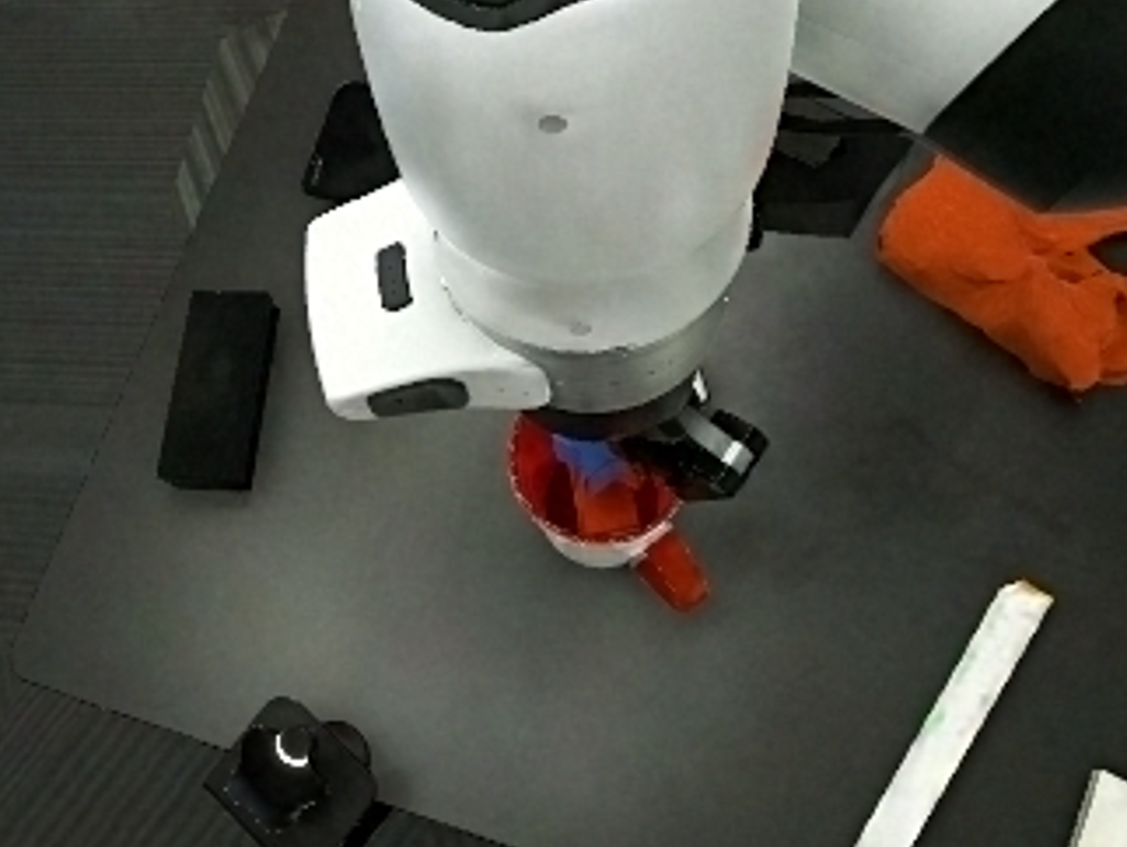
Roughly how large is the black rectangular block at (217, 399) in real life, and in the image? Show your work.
Real size ≈ 13.0 cm
Edge pixels: (203, 489), (235, 290)
Size in the image = √((235 − 203)² + (489 − 290)²) = 202 px
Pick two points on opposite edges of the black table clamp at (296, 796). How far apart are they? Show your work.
Real size ≈ 7.7 cm
Edge pixels: (254, 839), (359, 733)
Size in the image = √((359 − 254)² + (839 − 733)²) = 149 px
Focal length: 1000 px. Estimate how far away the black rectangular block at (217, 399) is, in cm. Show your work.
Distance from the camera = focal length × real size ÷ size in the image = 1000 × 13.0 ÷ 202 = 64.4 cm
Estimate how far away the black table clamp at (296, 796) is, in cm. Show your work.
Distance from the camera = focal length × real size ÷ size in the image = 1000 × 7.7 ÷ 149 = 51.7 cm
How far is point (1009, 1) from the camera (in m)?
0.191
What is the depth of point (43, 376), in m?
1.638
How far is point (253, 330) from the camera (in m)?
0.633
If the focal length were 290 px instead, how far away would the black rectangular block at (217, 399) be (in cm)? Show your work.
Distance from the camera = focal length × real size ÷ size in the image = 290 × 13.0 ÷ 202 = 18.7 cm
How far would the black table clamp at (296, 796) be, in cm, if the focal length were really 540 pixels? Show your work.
Distance from the camera = focal length × real size ÷ size in the image = 540 × 7.7 ÷ 149 = 27.9 cm
